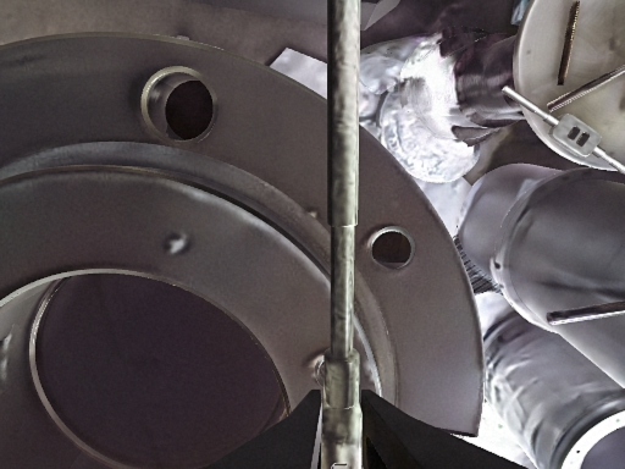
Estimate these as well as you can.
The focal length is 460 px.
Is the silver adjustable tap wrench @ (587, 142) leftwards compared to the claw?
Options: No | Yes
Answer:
No
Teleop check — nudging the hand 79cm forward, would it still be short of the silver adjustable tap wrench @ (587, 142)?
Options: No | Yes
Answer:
No
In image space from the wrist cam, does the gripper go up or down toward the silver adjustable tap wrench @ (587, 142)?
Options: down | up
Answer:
up
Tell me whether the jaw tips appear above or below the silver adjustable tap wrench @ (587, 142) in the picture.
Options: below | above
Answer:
below
